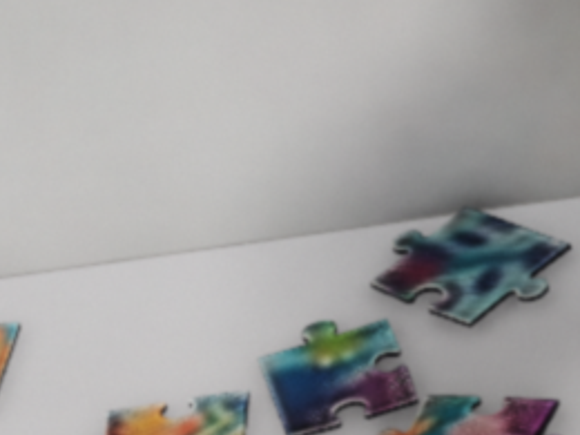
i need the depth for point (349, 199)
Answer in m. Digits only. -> 1.69
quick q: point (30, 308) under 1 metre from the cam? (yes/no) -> No
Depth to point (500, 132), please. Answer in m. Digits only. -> 1.67
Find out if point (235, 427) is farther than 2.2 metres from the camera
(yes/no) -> No
